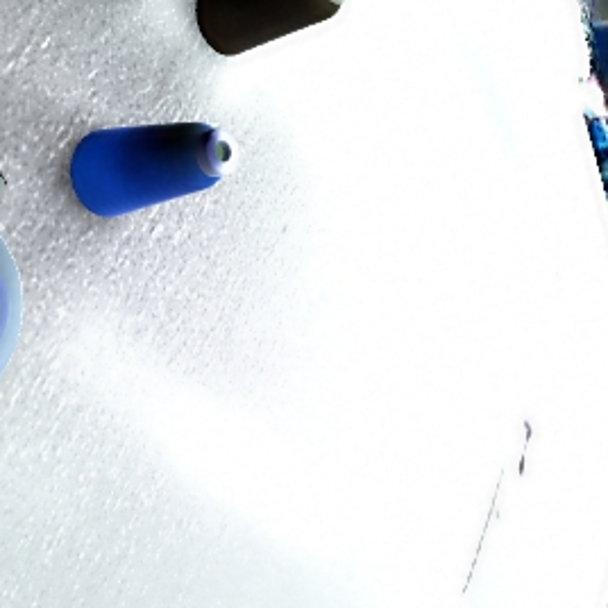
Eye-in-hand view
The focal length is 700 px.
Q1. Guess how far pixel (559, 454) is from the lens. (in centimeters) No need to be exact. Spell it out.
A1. one hundred eighteen centimetres

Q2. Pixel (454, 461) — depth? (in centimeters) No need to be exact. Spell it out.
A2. seventy-nine centimetres

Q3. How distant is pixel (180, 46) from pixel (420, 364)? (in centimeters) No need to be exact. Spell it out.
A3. forty-one centimetres

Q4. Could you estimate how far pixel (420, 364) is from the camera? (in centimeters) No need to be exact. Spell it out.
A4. seventy-one centimetres

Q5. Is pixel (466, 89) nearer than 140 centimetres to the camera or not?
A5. yes

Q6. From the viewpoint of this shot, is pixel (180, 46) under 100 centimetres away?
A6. yes

